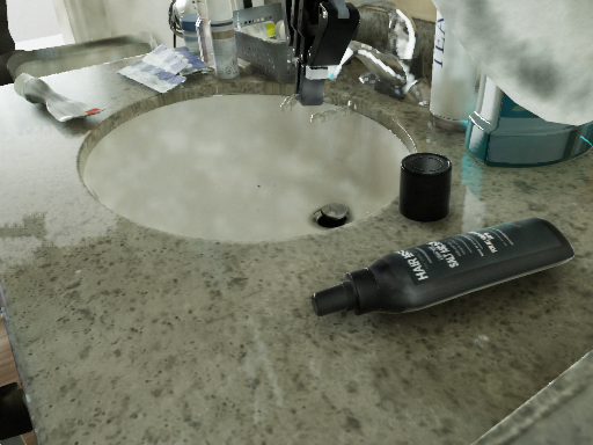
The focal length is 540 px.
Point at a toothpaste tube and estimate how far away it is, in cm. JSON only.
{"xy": [44, 96], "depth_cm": 72.3}
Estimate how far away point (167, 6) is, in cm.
148.5
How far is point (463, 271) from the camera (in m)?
0.343
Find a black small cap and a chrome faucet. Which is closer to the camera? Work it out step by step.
Black small cap: pixel (415, 187), depth ≈ 43.1 cm
Chrome faucet: pixel (387, 79), depth ≈ 67.6 cm
Depths: 43.1 < 67.6
Closer: black small cap
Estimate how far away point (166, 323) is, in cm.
36.4
